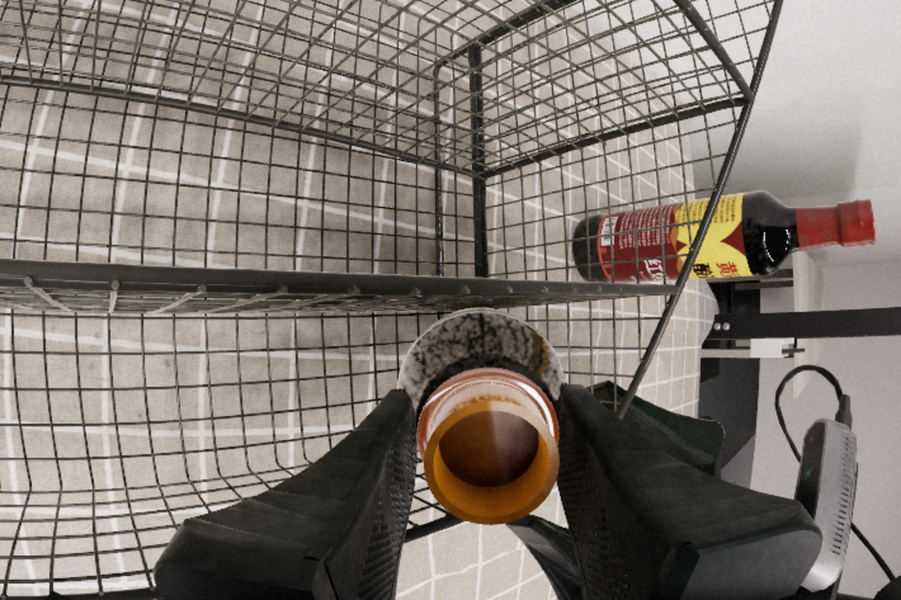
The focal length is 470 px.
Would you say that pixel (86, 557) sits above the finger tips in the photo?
no
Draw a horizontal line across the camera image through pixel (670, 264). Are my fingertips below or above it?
below
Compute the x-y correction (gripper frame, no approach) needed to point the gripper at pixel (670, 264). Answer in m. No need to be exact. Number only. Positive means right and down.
(0.15, 0.02)
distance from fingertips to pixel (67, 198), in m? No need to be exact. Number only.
0.19
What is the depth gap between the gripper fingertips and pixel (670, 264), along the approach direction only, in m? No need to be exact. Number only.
0.22
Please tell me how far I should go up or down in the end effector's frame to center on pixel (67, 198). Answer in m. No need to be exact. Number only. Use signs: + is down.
-0.06
